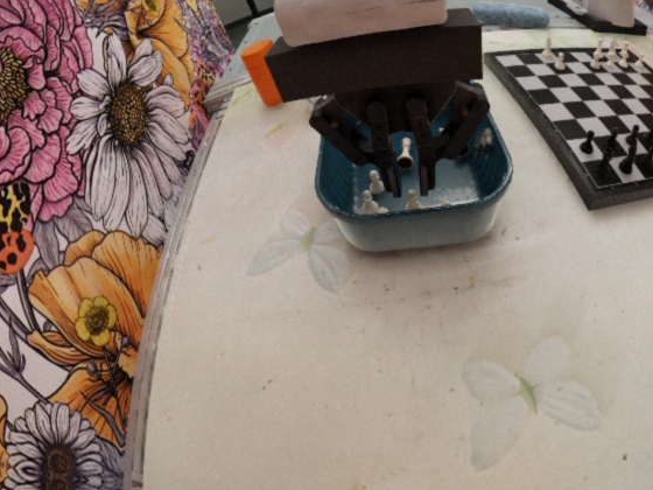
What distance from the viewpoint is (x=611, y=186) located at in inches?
9.24

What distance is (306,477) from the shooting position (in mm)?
204

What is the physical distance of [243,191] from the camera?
402 millimetres

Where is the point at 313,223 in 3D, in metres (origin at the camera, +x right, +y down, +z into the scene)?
(-0.014, -0.022, 0.338)

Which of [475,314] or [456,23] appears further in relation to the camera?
[475,314]

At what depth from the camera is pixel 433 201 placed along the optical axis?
1.000 feet

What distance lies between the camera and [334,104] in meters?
0.22

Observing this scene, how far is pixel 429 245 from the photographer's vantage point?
275 millimetres

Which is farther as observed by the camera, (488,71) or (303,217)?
(488,71)

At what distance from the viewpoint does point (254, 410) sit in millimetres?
245

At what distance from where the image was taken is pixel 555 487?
0.476 feet

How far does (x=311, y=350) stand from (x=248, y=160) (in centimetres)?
28.3

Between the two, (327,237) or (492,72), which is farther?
(492,72)

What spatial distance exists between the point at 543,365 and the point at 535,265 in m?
0.09

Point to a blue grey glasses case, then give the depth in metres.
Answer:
[485,12], 0.486 metres

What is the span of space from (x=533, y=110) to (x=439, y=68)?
11.52 inches

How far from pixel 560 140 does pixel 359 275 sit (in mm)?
260

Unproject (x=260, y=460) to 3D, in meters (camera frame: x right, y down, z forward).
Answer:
(-0.053, 0.169, 0.220)
